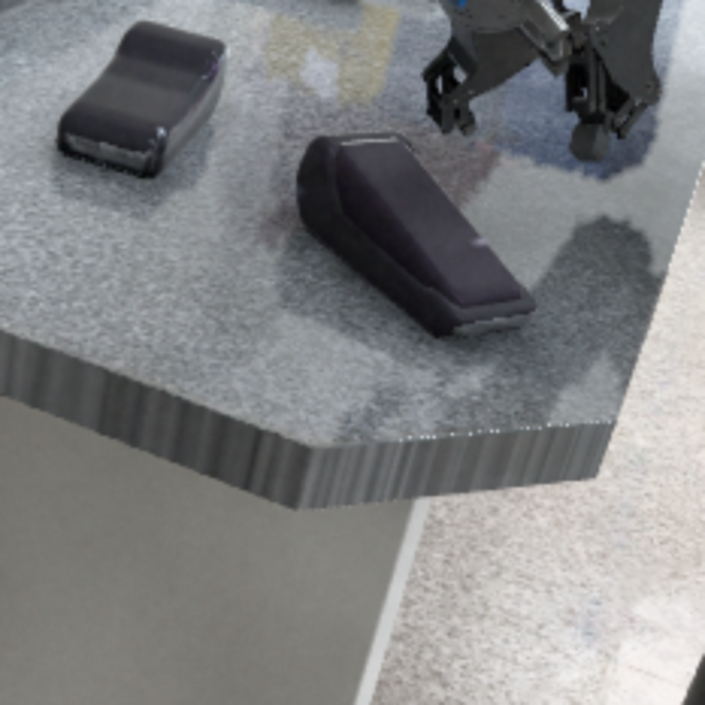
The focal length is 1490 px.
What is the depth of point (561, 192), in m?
1.084
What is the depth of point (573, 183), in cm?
110.4
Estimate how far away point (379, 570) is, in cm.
103.9
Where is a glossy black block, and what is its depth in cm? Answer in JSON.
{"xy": [352, 207], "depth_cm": 91.1}
